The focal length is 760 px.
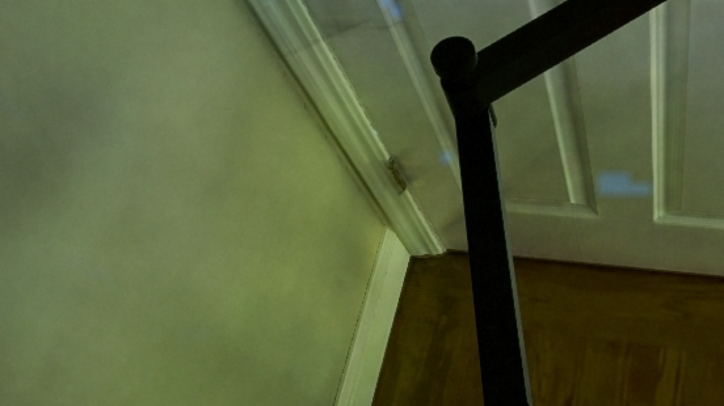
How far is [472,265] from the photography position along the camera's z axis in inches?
16.29

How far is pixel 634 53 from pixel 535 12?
13.8 cm

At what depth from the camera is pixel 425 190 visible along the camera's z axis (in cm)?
143.1

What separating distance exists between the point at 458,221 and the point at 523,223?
139 millimetres

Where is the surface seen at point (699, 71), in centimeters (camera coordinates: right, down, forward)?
(43.2, -17.0, 93.0)

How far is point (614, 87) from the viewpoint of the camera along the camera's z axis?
1007 mm

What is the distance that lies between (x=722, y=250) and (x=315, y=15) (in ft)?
2.756

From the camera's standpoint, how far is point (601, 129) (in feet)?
3.610

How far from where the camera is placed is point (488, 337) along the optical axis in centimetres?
39.0

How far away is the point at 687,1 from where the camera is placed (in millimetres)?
838

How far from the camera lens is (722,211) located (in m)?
1.206

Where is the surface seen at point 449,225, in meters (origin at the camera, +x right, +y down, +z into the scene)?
(0.178, 0.047, 1.542)

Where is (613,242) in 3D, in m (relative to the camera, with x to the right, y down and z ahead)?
(0.481, 0.077, 1.414)

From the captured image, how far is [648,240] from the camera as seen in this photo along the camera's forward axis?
4.479 ft

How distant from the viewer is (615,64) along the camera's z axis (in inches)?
38.06
